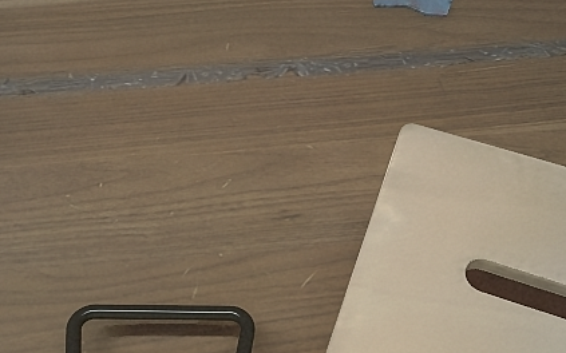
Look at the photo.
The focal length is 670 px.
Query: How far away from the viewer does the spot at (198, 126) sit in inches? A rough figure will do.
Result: 19 in.
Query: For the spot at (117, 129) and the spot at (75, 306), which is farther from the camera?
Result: The spot at (117, 129).
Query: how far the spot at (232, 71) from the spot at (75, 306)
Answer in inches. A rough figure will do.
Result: 9 in.
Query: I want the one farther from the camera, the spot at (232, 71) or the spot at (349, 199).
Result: The spot at (232, 71).
